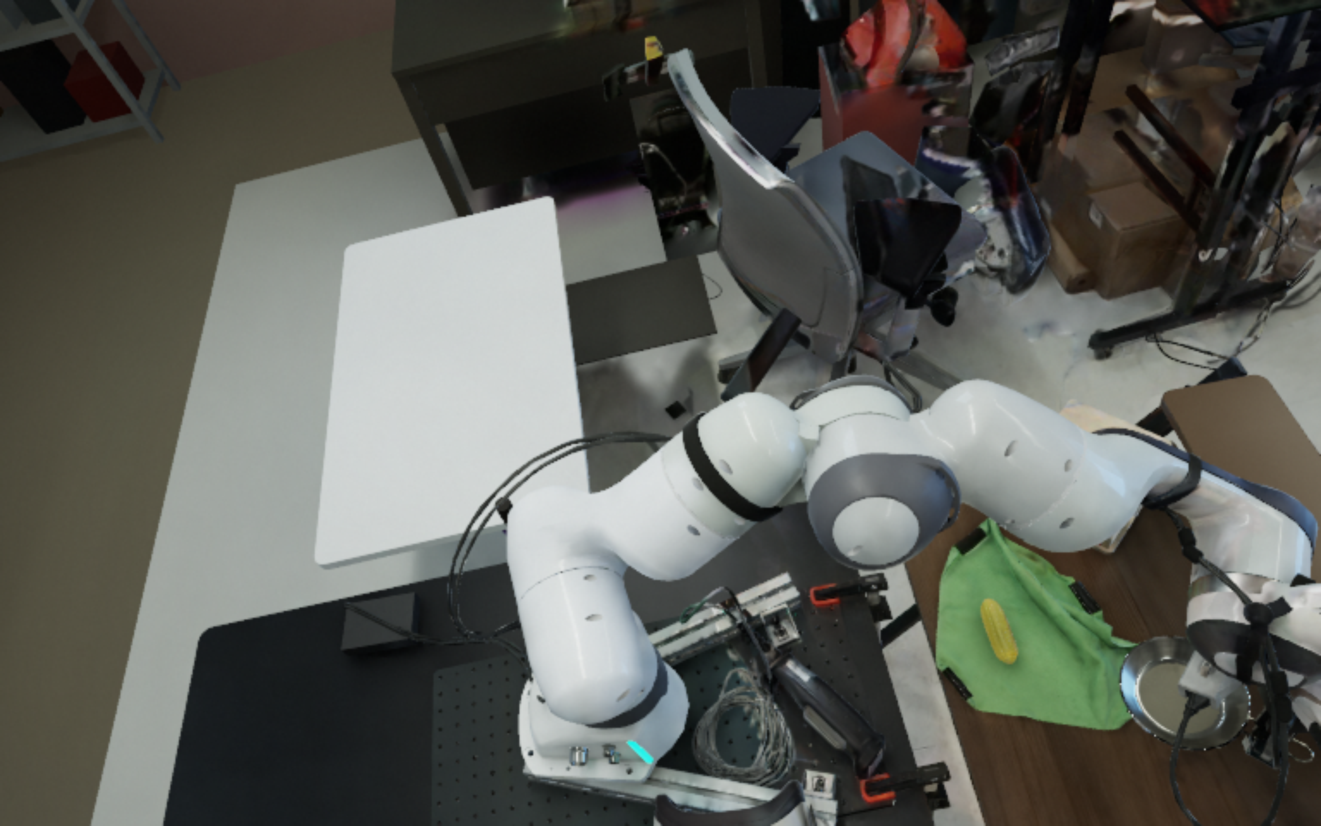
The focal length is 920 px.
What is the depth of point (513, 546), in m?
0.942
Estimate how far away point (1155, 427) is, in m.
1.429
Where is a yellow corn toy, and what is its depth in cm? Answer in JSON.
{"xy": [995, 613], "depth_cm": 126.9}
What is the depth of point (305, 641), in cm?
143.9
